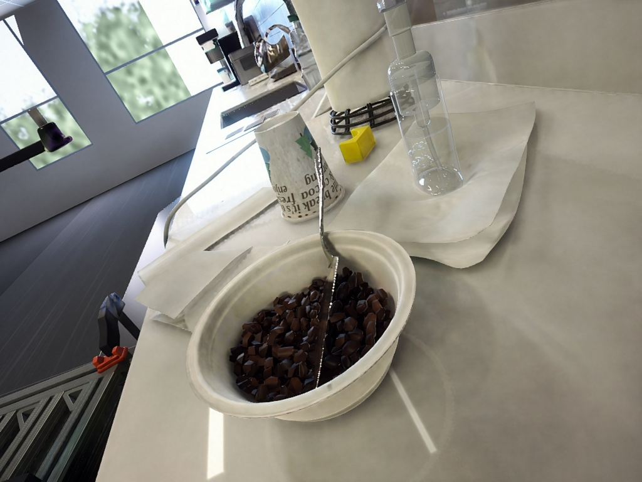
Input: Is the surface at (120, 429) out past 200 millimeters from the camera? (yes/no)
Output: yes
Input: Figure out whether the yellow block seen at (365, 141) or the clear soap pump bottle seen at (440, 172) is nearer the camera. Tell me briefly.
Output: The clear soap pump bottle is closest.
Input: Tell me the distance from the viewpoint to the black round wire holder seen at (348, 115). In mm, please. Tell me briefly.
Output: Its depth is about 652 millimeters.
Input: How far is the power cable seen at (193, 193) from where the picture was taken? In mm, please. Tell me briefly.
Output: The camera is 592 millimeters from the power cable seen at (193, 193).
Input: Determine whether the surface at (641, 245) or the surface at (434, 22) is closer to the camera. Tell me briefly.
Output: It's the surface at (641, 245).
Input: How far is the power cable seen at (193, 193) away from the black round wire holder seen at (348, 115)? In mm, please. Tell me briefly.
Output: approx 300 millimeters
Input: How far does the surface at (434, 22) sit from the surface at (641, 245)? In mm, please. Tell me briefly.
Output: It's about 617 millimeters.
Input: Taking 300 millimeters as the threshold, is the surface at (493, 50) beyond it from the camera? (yes/no)
Output: yes
